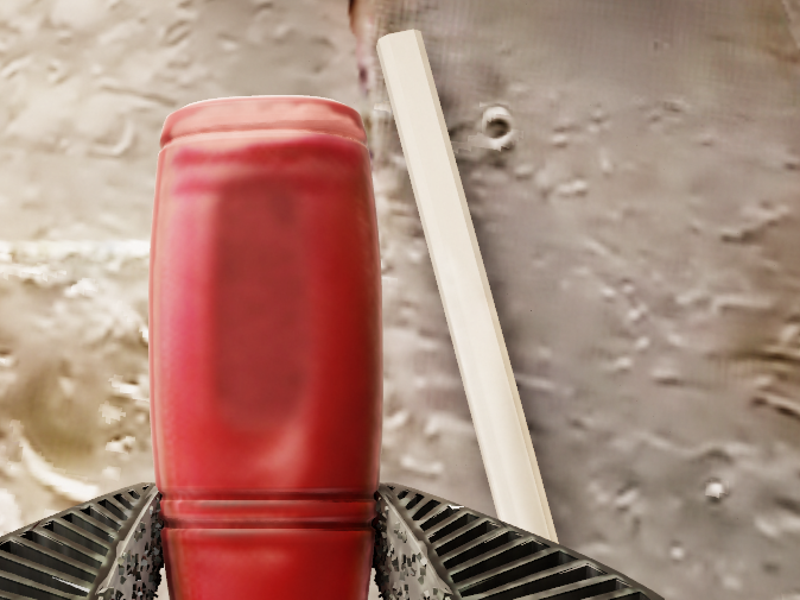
Right now, the pale wooden stick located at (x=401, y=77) is 11.8cm from the gripper tips.
